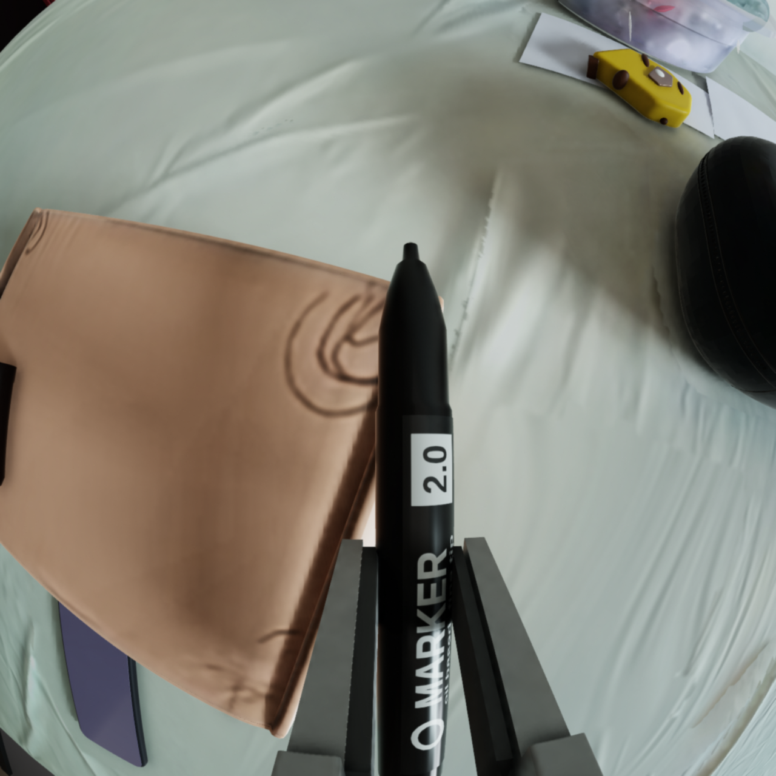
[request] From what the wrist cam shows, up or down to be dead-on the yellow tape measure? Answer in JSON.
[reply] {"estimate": "up"}
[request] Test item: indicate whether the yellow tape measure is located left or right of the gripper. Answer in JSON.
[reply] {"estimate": "right"}
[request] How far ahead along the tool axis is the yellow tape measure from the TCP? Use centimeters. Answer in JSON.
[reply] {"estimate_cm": 21.9}
